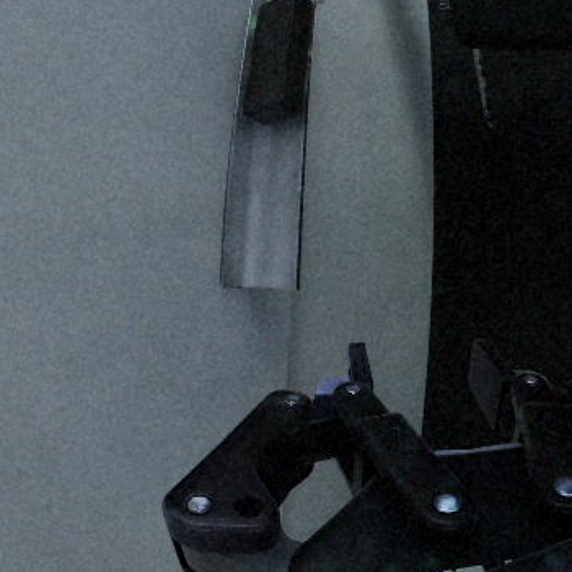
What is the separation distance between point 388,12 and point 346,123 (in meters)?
0.450

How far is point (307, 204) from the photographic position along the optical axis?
49.0 cm

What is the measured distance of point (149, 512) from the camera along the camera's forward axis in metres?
0.275

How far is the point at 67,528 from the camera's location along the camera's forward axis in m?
0.216

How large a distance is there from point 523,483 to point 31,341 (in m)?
0.237

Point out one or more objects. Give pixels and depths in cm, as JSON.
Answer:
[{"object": "black duster", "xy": [276, 74], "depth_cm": 31.2}]

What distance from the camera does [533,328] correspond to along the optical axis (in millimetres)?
974

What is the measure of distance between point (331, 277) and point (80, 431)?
39.0 centimetres

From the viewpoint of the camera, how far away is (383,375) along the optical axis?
0.766 meters

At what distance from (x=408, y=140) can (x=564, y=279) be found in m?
0.572

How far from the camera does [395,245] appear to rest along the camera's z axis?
79.8 centimetres

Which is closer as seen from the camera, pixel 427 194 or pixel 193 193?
pixel 193 193

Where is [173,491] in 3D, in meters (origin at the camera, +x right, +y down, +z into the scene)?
(-0.024, 0.043, 0.078)

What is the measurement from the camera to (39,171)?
203 millimetres

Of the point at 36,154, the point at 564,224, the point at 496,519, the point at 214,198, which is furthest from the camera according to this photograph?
the point at 564,224

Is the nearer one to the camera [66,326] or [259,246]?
[66,326]

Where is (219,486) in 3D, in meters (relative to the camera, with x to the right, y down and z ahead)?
(-0.015, 0.043, 0.081)

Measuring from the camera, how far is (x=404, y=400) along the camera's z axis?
0.923 meters
